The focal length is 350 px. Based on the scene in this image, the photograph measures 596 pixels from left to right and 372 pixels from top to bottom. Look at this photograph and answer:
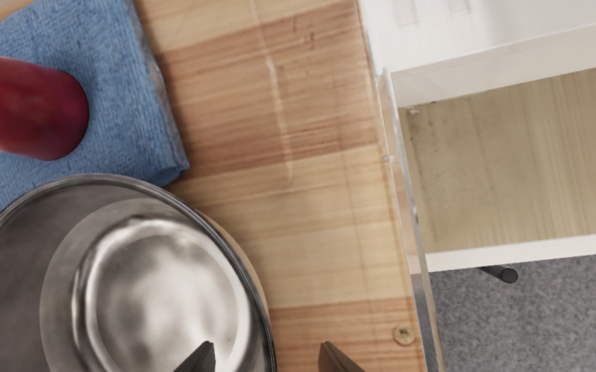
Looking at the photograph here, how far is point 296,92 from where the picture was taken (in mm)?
145

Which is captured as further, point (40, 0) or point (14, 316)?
point (40, 0)

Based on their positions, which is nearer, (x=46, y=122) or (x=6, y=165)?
(x=46, y=122)

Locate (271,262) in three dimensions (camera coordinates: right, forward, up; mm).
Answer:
(-12, 143, -32)

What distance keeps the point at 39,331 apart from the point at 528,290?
30.69 inches

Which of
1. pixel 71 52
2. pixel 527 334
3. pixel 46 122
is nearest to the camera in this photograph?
pixel 46 122

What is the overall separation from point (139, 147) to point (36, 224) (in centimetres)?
4.9

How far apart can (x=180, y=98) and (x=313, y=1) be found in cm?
6.9

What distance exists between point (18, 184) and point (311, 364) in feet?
0.507

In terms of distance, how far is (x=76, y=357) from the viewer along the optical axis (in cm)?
14.5

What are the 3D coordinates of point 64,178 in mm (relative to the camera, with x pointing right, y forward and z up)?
(-76, 105, 2)

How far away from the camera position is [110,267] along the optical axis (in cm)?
14.9

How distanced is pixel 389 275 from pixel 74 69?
162 millimetres

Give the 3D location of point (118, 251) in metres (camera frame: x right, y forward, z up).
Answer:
(-0.082, 0.149, -0.030)

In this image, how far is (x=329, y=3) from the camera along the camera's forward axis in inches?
5.69

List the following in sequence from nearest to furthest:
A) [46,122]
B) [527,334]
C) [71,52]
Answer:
[46,122] → [71,52] → [527,334]

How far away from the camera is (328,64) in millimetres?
143

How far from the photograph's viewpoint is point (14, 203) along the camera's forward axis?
10.7 centimetres

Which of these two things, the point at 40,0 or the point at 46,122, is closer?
the point at 46,122

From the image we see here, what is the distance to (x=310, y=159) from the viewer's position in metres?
0.143

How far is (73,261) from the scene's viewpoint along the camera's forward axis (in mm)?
145

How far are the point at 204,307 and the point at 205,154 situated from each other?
65 mm

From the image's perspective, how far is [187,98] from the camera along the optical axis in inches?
5.90
